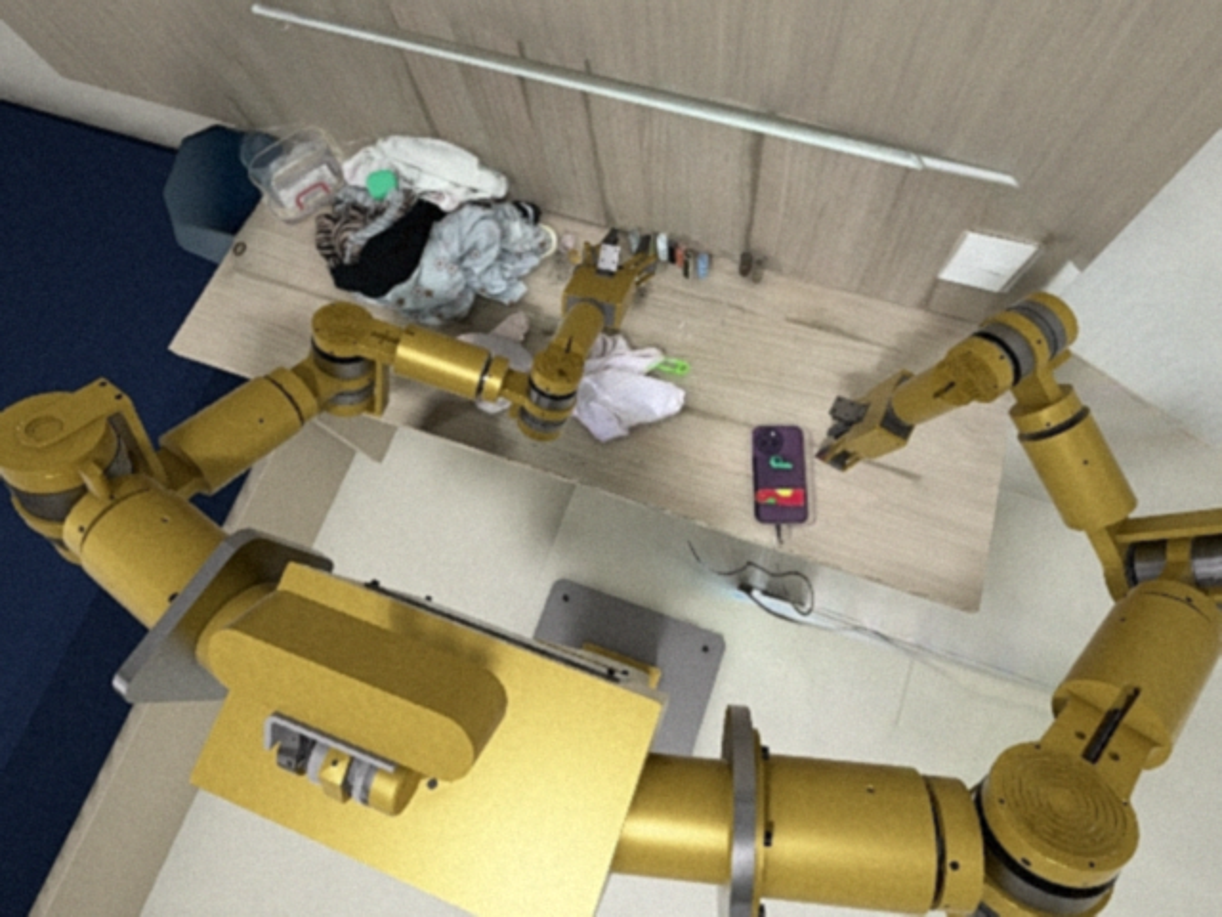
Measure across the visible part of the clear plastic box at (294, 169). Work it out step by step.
Real size ≈ 14.4 cm
Edges: (277, 141), (320, 209)
Size in pixels = √((320 − 277)² + (209 − 141)²) = 80 px
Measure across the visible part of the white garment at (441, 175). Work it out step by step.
Real size ≈ 26.3 cm
Edges: (359, 152), (505, 193)
Size in pixels = √((505 − 359)² + (193 − 152)²) = 152 px
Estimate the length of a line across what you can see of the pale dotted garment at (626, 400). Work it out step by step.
Real size ≈ 15.1 cm
Edges: (613, 437), (646, 347)
Size in pixels = √((646 − 613)² + (437 − 347)²) = 96 px
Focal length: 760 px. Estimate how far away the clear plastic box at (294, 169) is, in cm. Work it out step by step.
Depth = focal length × real size / size in pixels = 760 × 14.4 / 80 = 136.8 cm
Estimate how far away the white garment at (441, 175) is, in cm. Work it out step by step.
Depth = focal length × real size / size in pixels = 760 × 26.3 / 152 = 131.5 cm
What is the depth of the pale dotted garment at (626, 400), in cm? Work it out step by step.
Depth = focal length × real size / size in pixels = 760 × 15.1 / 96 = 119.5 cm
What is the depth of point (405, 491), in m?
2.022
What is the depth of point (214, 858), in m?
1.815
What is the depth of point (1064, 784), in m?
0.539
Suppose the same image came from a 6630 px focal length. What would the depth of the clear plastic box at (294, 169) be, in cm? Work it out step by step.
Depth = focal length × real size / size in pixels = 6630 × 14.4 / 80 = 1193.4 cm
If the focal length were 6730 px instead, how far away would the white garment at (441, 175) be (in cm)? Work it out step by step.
Depth = focal length × real size / size in pixels = 6730 × 26.3 / 152 = 1164.5 cm
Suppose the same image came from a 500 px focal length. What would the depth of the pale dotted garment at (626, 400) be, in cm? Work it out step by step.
Depth = focal length × real size / size in pixels = 500 × 15.1 / 96 = 78.6 cm
